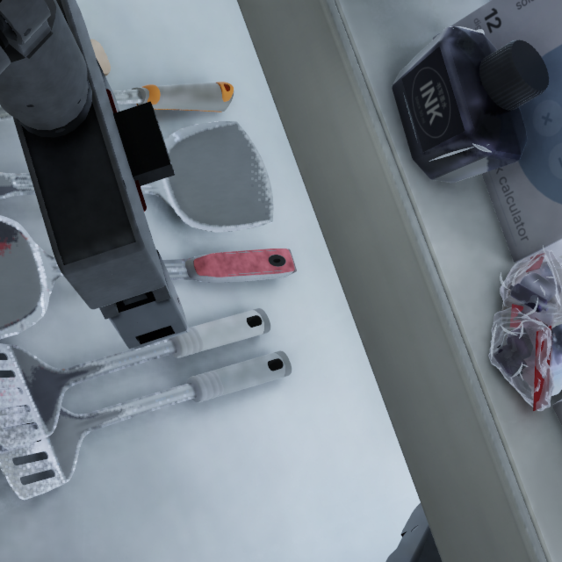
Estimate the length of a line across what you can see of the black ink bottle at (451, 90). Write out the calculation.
True size ≈ 6.6 cm
Opposite edges: (434, 37), (479, 174)
Size in pixels = √((479 - 434)² + (174 - 37)²) = 144 px
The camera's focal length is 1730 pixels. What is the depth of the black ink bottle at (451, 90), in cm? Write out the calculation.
Distance = focal length · true size / size in pixels = 1730 · 6.6 / 144 = 79.3 cm
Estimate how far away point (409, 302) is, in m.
0.78
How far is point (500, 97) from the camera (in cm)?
77.5
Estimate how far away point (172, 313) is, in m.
1.06
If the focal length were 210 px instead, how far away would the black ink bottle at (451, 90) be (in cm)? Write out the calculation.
Distance = focal length · true size / size in pixels = 210 · 6.6 / 144 = 9.6 cm
